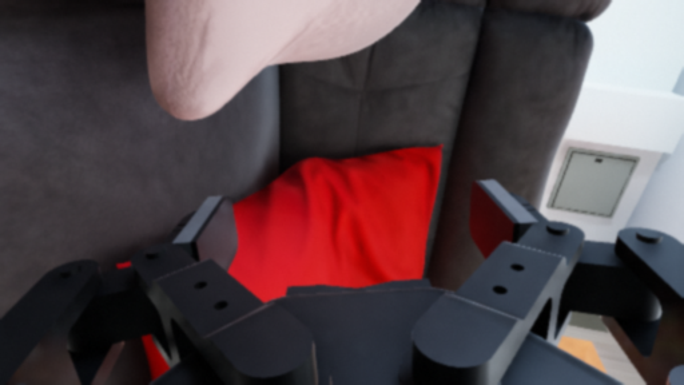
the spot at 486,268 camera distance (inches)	3.2
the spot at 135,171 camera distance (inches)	11.4
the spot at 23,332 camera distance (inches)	3.1
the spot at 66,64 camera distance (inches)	9.4
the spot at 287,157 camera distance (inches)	26.3
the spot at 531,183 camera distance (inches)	28.9
